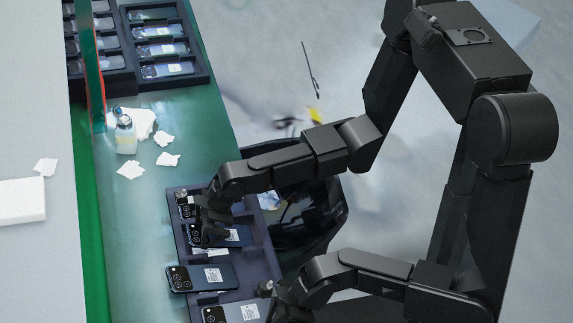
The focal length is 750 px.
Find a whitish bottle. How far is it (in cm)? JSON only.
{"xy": [126, 137], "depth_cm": 200.7}
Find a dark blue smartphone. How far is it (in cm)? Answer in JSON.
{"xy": [199, 277], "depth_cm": 169.0}
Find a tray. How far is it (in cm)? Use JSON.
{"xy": [151, 84], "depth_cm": 226.1}
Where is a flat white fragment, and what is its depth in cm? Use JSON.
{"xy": [166, 160], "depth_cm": 202.7}
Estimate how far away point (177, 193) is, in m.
1.683
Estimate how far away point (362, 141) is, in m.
1.724
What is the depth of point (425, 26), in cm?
131.6
